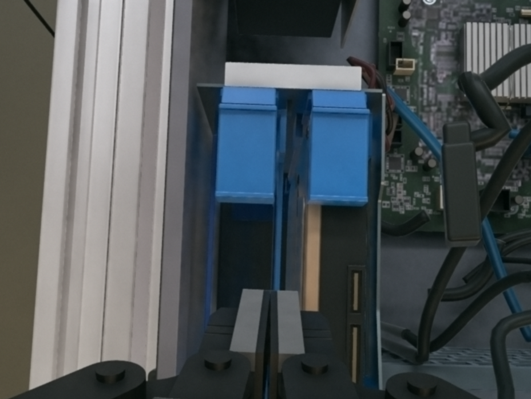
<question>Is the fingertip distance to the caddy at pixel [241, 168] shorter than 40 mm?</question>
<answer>No</answer>
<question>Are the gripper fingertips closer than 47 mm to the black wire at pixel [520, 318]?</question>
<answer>No</answer>
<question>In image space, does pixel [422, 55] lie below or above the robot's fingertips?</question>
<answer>Above</answer>
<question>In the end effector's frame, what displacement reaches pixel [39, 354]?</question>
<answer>Left by 132 mm, down by 96 mm, forward by 182 mm</answer>
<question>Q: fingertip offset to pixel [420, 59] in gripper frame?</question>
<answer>Right by 81 mm, up by 64 mm, forward by 226 mm</answer>
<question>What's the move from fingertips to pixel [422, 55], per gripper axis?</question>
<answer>Right by 82 mm, up by 65 mm, forward by 227 mm</answer>
